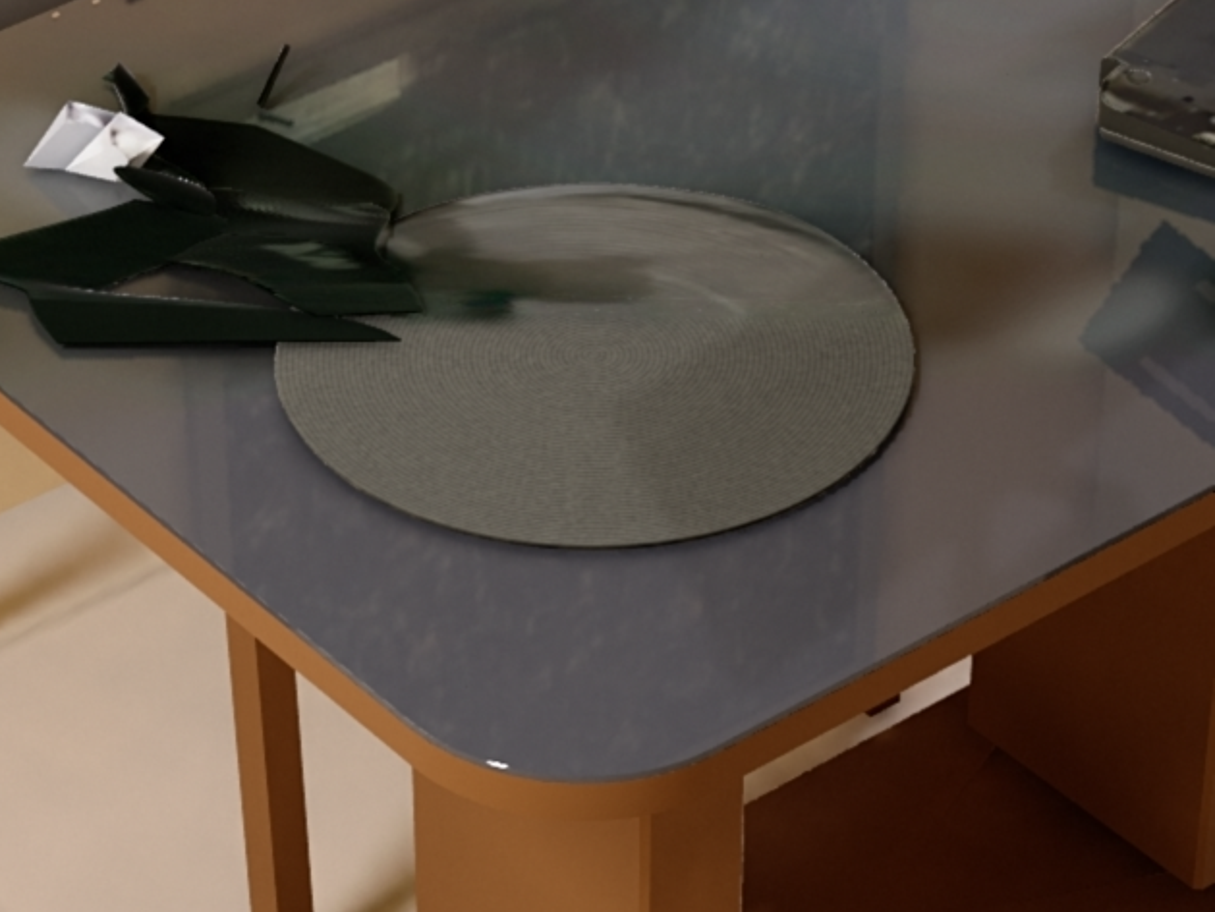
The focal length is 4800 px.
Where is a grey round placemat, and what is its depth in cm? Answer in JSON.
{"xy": [568, 333], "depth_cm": 291.1}
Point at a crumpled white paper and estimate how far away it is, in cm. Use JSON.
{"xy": [84, 145], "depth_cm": 305.3}
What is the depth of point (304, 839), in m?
3.480
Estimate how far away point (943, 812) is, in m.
3.692
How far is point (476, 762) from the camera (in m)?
2.603
